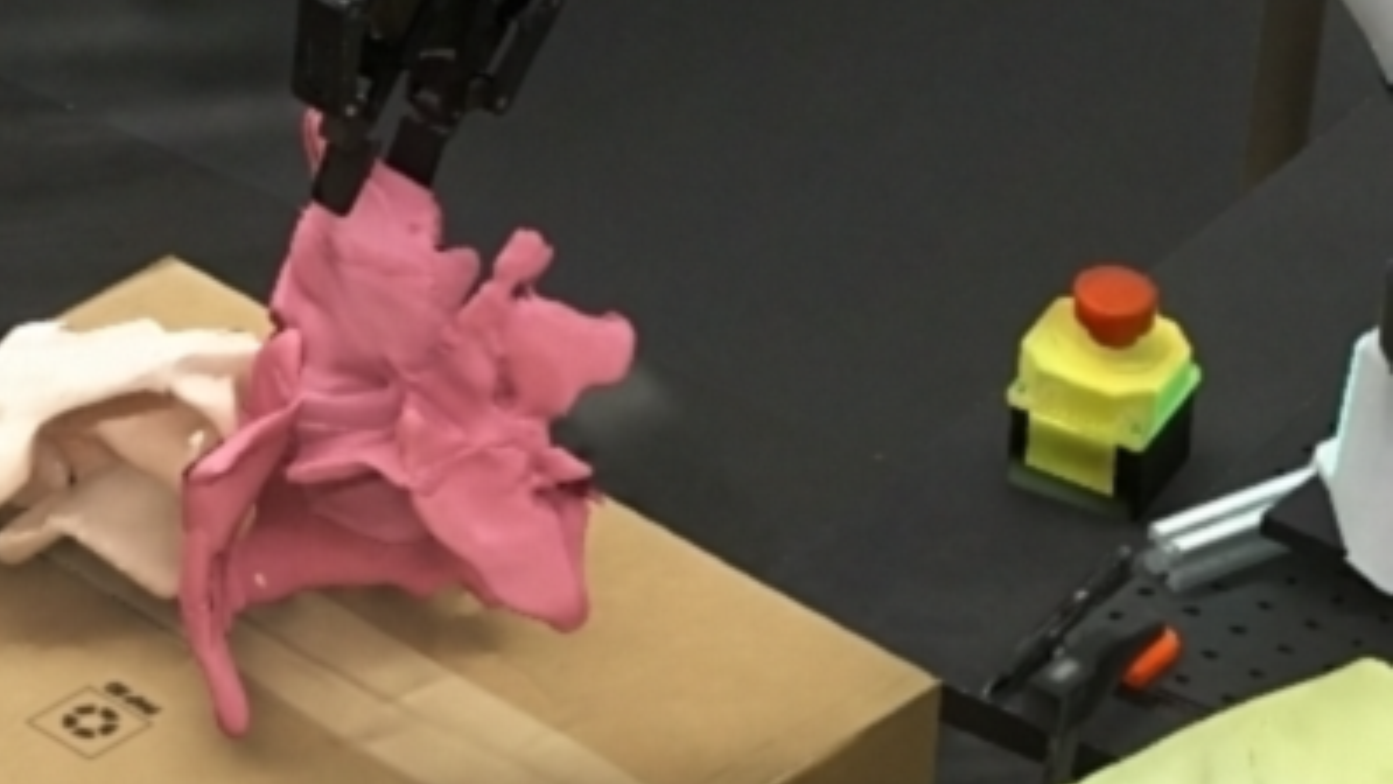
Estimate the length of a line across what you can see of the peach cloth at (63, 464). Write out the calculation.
Physical size: about 9.7 cm
Endpoints: (42, 549), (97, 329)
Apparent size = sqrt((97 - 42)^2 + (549 - 329)^2) = 227 px
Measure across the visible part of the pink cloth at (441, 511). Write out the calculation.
Physical size: about 15.5 cm
Endpoints: (242, 420), (584, 577)
Apparent size = sqrt((584 - 242)^2 + (577 - 420)^2) = 376 px
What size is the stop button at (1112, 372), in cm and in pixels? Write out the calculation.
Physical size: about 11.2 cm
Endpoints: (1076, 503), (1140, 276)
Apparent size = sqrt((1140 - 1076)^2 + (503 - 276)^2) = 236 px
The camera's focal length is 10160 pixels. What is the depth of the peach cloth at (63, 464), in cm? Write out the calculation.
Depth = focal length * physical size / apparent size = 10160 * 9.7 / 227 = 434.1 cm
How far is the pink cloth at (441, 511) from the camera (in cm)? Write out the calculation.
Depth = focal length * physical size / apparent size = 10160 * 15.5 / 376 = 418.8 cm
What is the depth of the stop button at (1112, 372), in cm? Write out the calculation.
Depth = focal length * physical size / apparent size = 10160 * 11.2 / 236 = 482.2 cm
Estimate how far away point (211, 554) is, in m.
4.210
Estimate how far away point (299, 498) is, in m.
4.302
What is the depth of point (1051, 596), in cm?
473.9
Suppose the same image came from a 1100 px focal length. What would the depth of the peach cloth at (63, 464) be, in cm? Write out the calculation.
Depth = focal length * physical size / apparent size = 1100 * 9.7 / 227 = 47.0 cm
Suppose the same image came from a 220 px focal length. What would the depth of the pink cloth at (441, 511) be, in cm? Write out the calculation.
Depth = focal length * physical size / apparent size = 220 * 15.5 / 376 = 9.1 cm
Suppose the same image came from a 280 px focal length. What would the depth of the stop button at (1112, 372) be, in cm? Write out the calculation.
Depth = focal length * physical size / apparent size = 280 * 11.2 / 236 = 13.3 cm
